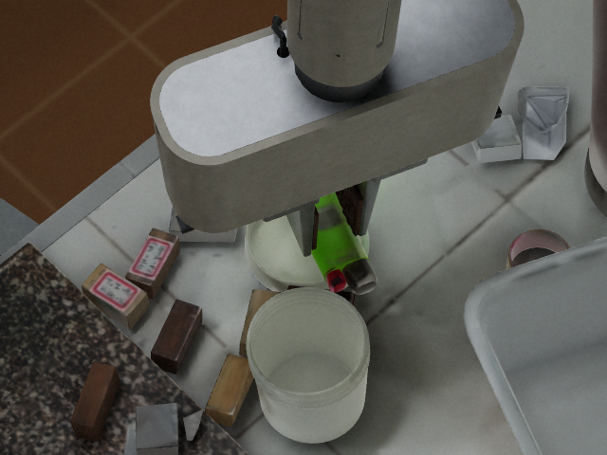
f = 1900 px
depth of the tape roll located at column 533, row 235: 37 inches
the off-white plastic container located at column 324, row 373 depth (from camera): 36 inches
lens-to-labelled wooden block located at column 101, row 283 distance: 37 inches
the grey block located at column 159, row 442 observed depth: 34 inches
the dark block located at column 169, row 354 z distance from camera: 36 inches
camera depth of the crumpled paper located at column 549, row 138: 38 inches
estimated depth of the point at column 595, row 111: 35 inches
